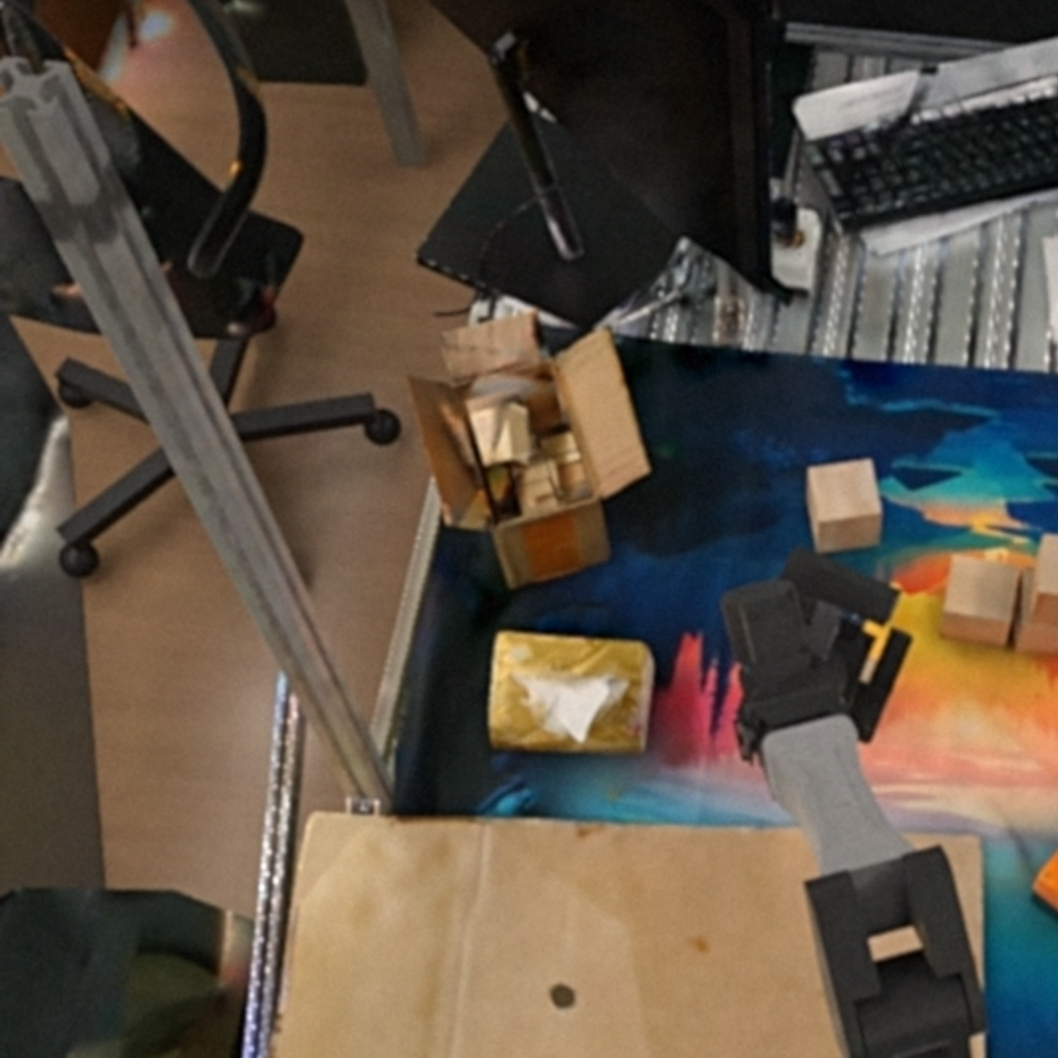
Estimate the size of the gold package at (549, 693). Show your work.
Real span ≈ 13.8 cm
Edge pixels: (491, 689), (650, 701)
Span in pixels = √((650 - 491)² + (701 - 689)²) = 159 px
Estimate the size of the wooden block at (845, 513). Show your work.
Real span ≈ 8.1 cm
Edge pixels: (838, 463), (850, 548)
Span in pixels = √((850 - 838)² + (548 - 463)²) = 86 px
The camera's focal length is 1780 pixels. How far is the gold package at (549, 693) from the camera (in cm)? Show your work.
Distance from the camera = focal length × real span / span in pixels = 1780 × 13.8 / 159 = 154.5 cm
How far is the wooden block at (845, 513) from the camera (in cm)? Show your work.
Distance from the camera = focal length × real span / span in pixels = 1780 × 8.1 / 86 = 167.7 cm
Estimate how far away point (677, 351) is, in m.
1.74
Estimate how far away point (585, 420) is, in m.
1.58
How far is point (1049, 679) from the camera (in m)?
1.60
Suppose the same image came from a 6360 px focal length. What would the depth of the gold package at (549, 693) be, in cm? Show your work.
Distance from the camera = focal length × real span / span in pixels = 6360 × 13.8 / 159 = 552.0 cm
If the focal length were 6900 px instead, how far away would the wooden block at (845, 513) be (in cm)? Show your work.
Distance from the camera = focal length × real span / span in pixels = 6900 × 8.1 / 86 = 649.9 cm
